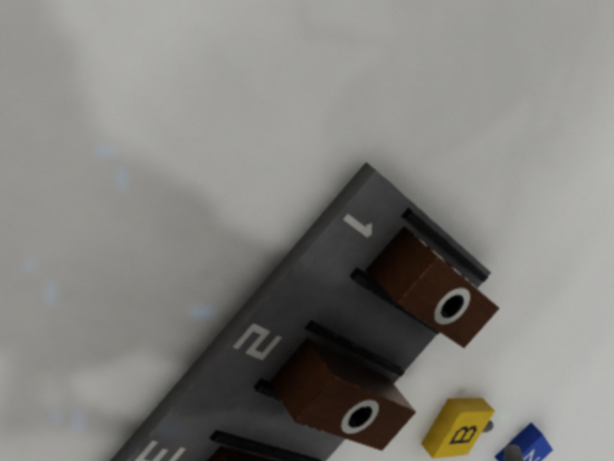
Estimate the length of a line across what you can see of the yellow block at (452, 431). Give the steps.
Real size ≈ 3.5 cm
Edges: (430, 455), (483, 398)
Apparent size = √((483 - 430)² + (455 - 398)²) = 78 px
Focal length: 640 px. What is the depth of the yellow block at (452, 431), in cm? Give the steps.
Distance from the camera = focal length × real size / apparent size = 640 × 3.5 / 78 = 28.7 cm
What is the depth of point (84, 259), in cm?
15.5
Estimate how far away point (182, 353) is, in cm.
18.6
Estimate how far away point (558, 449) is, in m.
0.37
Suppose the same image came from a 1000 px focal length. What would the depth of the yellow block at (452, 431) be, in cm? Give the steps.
Distance from the camera = focal length × real size / apparent size = 1000 × 3.5 / 78 = 44.9 cm
